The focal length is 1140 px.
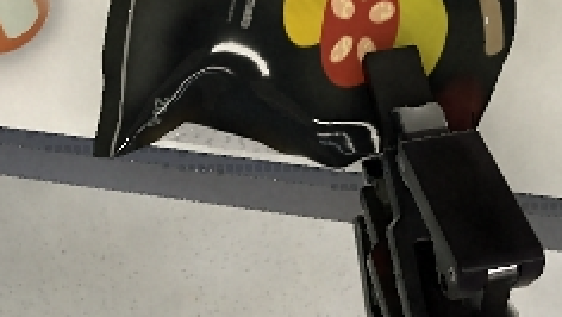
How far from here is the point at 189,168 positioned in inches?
22.12

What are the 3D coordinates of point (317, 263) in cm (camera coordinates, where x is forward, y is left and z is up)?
(119.4, -3.8, -10.9)

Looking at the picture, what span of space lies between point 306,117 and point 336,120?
0.01 m

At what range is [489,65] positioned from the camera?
0.42m

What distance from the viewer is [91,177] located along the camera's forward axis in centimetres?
60.1

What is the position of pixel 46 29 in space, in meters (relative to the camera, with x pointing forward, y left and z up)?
(0.574, 0.120, 0.066)

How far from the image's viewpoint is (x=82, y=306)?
1187 millimetres

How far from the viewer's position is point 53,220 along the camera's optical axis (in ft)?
4.03

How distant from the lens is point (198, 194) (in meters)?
0.60

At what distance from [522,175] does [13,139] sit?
0.25 metres

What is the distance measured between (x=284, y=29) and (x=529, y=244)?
128 mm

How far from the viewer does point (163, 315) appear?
3.870 ft

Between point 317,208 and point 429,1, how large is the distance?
179 millimetres

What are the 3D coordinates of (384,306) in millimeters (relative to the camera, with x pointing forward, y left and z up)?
(423, -37, -54)

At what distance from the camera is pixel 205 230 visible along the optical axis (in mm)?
1215

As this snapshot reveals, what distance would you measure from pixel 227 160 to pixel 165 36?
12.2 cm

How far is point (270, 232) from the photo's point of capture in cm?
121.0
